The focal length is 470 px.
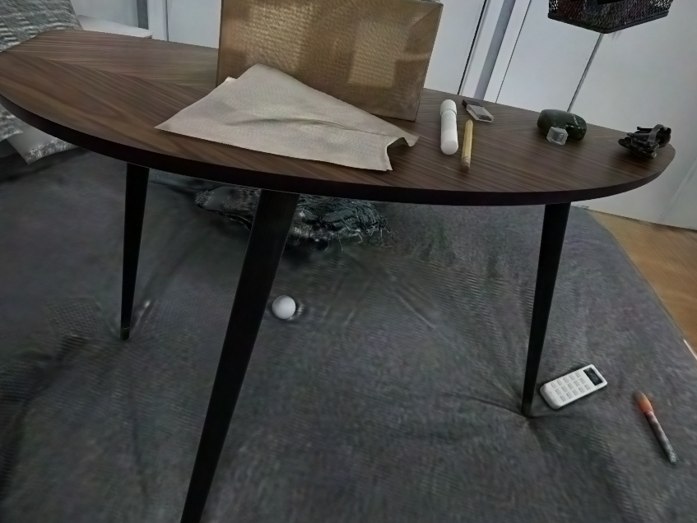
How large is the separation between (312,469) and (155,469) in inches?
7.86

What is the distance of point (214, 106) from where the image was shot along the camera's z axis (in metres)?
0.37

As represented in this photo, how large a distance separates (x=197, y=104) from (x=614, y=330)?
3.264ft

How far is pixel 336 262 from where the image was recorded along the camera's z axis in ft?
3.34

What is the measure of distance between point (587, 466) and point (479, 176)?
60.0 centimetres

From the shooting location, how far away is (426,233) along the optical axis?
1.19 metres

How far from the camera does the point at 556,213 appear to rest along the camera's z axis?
60.3 cm

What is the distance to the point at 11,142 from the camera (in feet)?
3.40

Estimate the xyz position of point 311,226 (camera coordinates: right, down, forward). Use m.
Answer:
(-0.082, -0.079, 1.044)

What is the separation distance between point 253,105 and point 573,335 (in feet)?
2.82

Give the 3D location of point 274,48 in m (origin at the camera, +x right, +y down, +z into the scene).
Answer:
(-0.067, -0.193, 0.418)

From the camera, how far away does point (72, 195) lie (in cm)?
106.2

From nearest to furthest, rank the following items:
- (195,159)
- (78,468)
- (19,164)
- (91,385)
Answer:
(195,159) → (78,468) → (91,385) → (19,164)

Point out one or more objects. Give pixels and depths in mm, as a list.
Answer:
- white remote (567, 385): 853 mm
- white stick (450, 112): 460 mm
- brown folded paper napkin (319, 119): 377 mm
- mesh pen bin (664, 11): 367 mm

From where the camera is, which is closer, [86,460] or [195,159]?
[195,159]

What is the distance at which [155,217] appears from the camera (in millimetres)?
1044

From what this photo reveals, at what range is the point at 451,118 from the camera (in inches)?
17.27

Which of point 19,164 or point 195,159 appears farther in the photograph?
point 19,164
